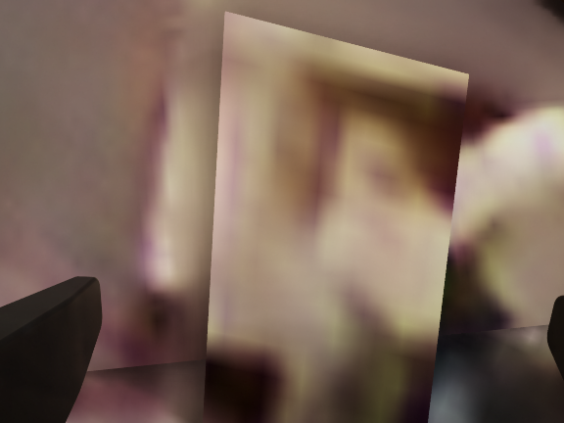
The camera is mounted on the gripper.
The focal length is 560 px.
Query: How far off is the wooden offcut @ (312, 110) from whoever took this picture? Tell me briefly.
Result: 141 millimetres or so.
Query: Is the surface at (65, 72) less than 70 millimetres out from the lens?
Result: No.
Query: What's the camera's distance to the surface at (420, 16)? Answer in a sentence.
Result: I'd estimate 162 millimetres.
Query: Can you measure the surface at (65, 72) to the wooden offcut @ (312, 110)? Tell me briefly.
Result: About 73 millimetres apart.
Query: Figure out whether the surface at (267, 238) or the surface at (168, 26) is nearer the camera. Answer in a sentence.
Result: The surface at (267, 238) is closer to the camera.
